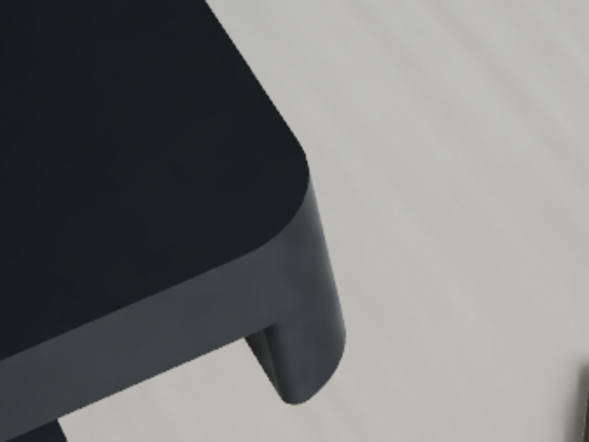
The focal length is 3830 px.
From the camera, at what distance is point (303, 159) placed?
0.672 feet

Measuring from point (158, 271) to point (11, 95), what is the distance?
17 millimetres

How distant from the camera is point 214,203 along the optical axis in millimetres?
204

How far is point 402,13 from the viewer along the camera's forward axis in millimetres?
483

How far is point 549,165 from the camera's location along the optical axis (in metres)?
0.46

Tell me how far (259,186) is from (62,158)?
0.46 inches

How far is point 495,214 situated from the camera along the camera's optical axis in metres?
0.46

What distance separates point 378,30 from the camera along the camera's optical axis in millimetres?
482

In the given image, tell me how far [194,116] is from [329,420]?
235 millimetres

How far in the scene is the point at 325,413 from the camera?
1.451 ft

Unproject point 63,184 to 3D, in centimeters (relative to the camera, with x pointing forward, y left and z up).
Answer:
(20.7, 1.2, 0.2)

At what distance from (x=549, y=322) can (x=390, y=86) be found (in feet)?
0.14

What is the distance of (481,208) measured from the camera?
1.507 feet

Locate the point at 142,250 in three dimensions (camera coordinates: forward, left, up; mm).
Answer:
(202, 8, -2)

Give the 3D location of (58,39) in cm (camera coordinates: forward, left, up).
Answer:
(21.5, 1.3, 1.0)

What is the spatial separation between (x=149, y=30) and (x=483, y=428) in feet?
0.75

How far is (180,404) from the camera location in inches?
17.57
